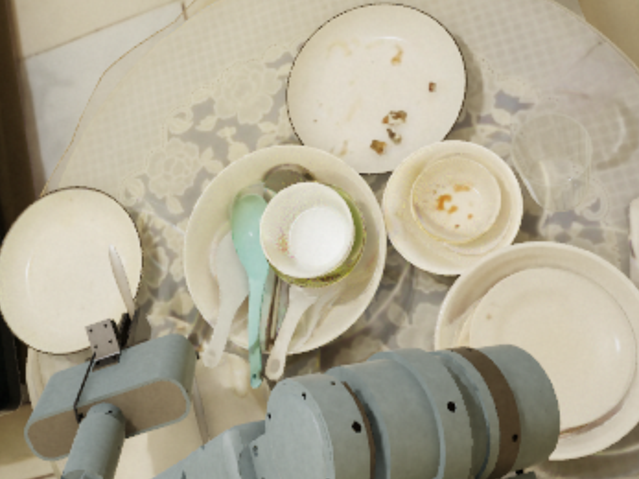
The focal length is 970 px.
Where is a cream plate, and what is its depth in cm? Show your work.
Location: (358, 69)
Edge pixels: (302, 46), (454, 125)
Size in pixels = √((454 − 302)² + (125 − 46)²) = 171 px
Actual size ≈ 20.1 cm
Depth = focal length × actual size / size in pixels = 970 × 20.1 / 171 = 114.0 cm
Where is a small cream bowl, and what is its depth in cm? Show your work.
Location: (466, 196)
Edge pixels: (410, 199), (500, 199)
Size in pixels = 500 − 410 = 90 px
Actual size ≈ 9.2 cm
Depth = focal length × actual size / size in pixels = 970 × 9.2 / 90 = 99.2 cm
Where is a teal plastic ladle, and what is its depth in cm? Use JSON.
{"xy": [251, 218], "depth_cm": 111.2}
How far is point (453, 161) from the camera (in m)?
1.025
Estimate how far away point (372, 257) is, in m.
1.046
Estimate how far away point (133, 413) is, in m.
0.871
